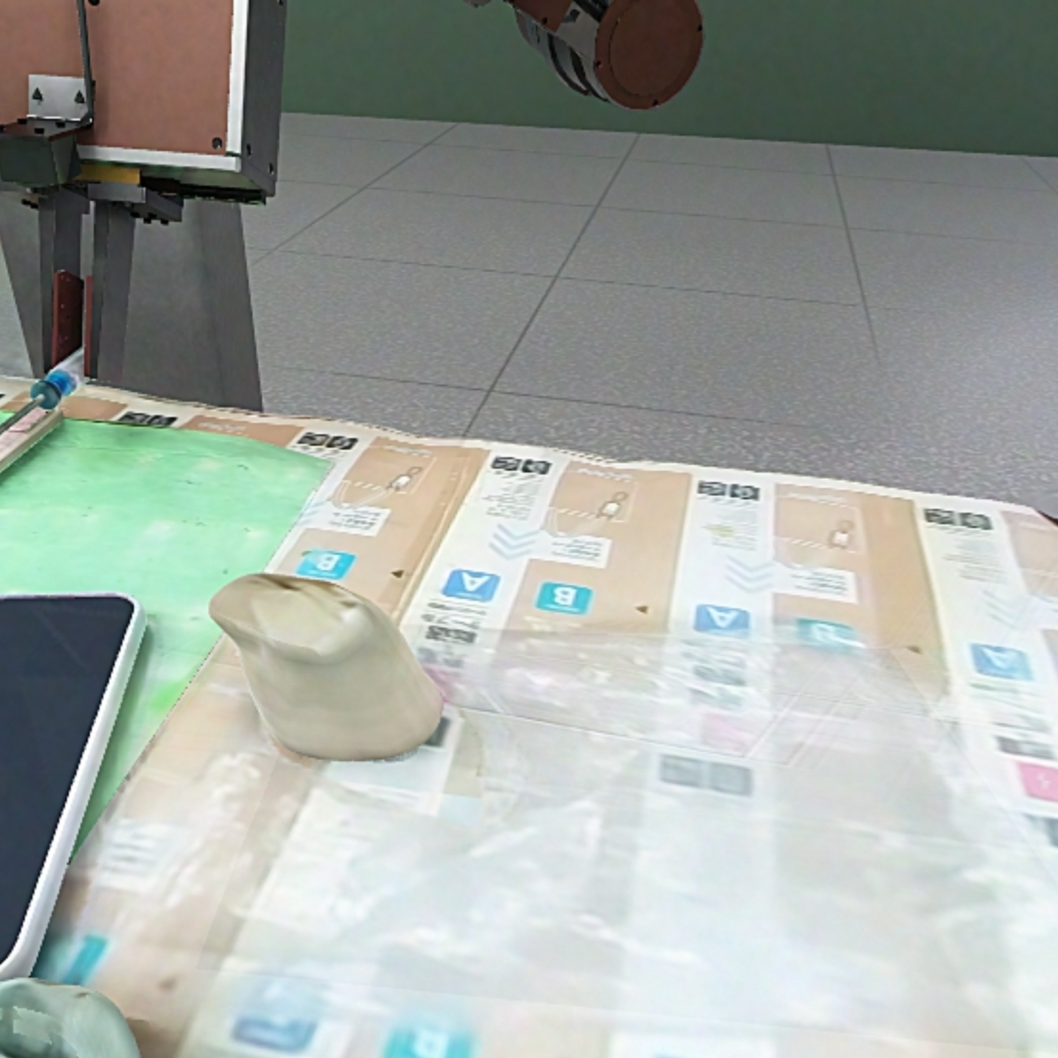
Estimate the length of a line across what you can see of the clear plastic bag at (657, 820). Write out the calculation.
Actual span ≈ 22.2 cm
Opposite edges: (268, 782), (1038, 858)
Span in the image = √((1038 - 268)² + (858 - 782)²) = 774 px
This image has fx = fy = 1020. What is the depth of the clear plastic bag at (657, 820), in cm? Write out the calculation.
Depth = focal length × actual span / span in the image = 1020 × 22.2 / 774 = 29.3 cm
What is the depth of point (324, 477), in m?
0.47
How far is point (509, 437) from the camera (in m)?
2.18
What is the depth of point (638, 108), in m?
0.63
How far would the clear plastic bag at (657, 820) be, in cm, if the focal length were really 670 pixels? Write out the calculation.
Depth = focal length × actual span / span in the image = 670 × 22.2 / 774 = 19.2 cm
